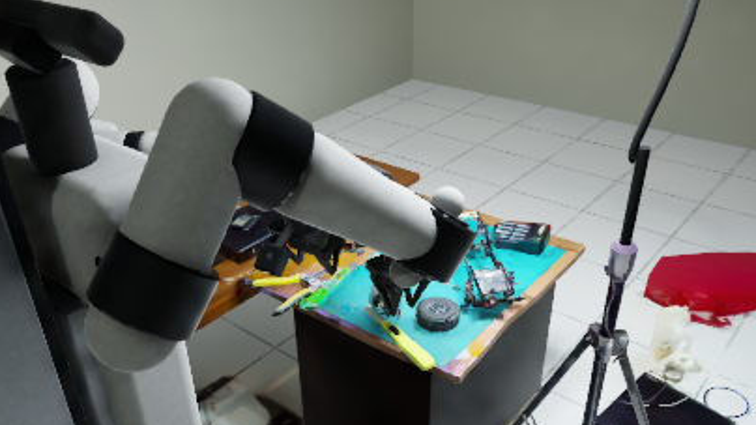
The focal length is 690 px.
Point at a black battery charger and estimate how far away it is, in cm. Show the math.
Location: (511, 233)
Opposite edges: (492, 235), (549, 240)
Size in pixels = √((549 − 492)² + (240 − 235)²) = 57 px
Physical size ≈ 11.2 cm
Depth = focal length × physical size ÷ size in pixels = 690 × 11.2 ÷ 57 = 135.6 cm
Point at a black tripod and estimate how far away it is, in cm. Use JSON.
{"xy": [601, 339], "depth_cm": 107.6}
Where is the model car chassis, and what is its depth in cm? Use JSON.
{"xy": [506, 283], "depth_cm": 118.1}
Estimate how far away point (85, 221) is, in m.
0.587
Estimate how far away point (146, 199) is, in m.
0.545
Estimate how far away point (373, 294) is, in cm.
123.8
